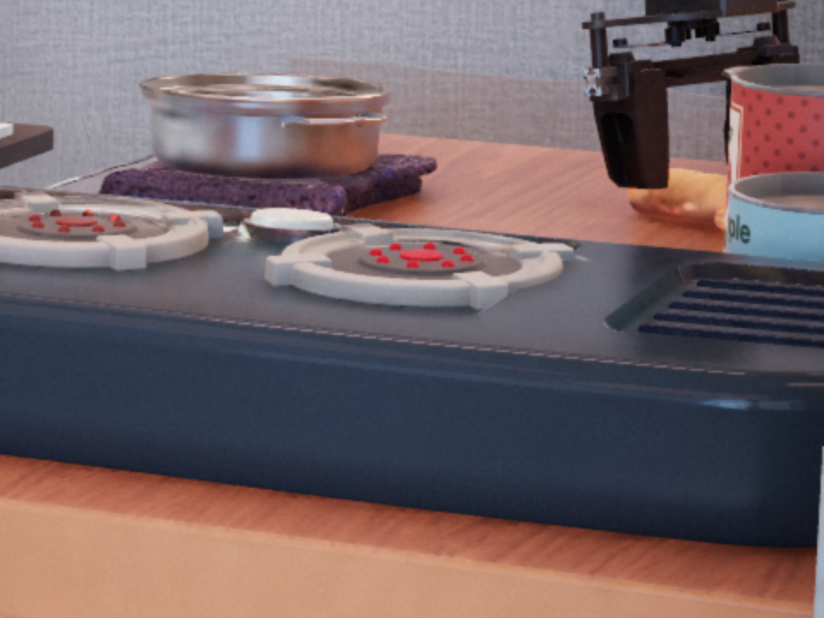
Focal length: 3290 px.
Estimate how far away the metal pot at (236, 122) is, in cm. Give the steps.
Physical size ≈ 8.9 cm
Opposite edges: (151, 126), (380, 126)
Size in the image = 380 - 151 = 229 px
Distance = focal length * physical size / size in the image = 3290 * 8.9 / 229 = 127.9 cm
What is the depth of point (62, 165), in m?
1.675
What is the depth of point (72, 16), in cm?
165.5
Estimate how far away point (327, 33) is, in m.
1.570
